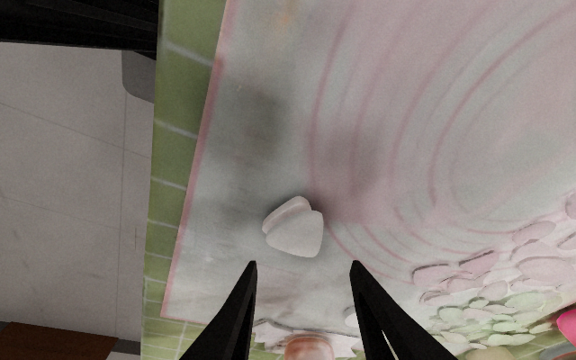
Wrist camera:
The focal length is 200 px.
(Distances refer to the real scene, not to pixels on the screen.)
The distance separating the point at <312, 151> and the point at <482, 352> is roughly 38.7 centimetres.
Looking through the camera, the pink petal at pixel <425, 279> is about 18.4 centimetres away.
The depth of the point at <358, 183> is 13.1 centimetres.
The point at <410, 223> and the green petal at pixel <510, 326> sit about 22.2 centimetres from each other.
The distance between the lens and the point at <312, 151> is 11.9 centimetres.
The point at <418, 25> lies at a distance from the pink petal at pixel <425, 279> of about 20.2 centimetres.
